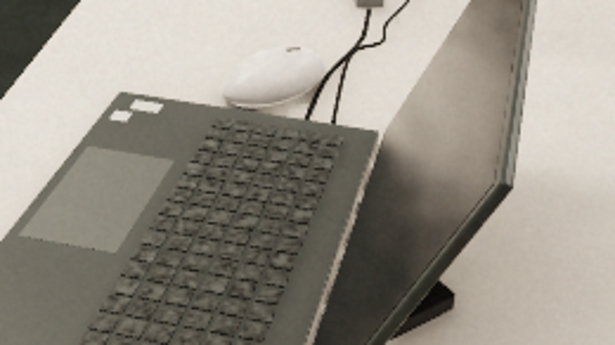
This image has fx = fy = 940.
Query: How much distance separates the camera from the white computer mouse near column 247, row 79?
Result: That's 0.828 m.
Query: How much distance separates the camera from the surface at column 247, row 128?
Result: That's 0.783 m.
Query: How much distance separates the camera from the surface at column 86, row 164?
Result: That's 0.740 m.
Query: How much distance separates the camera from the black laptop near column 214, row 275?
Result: That's 0.640 m.
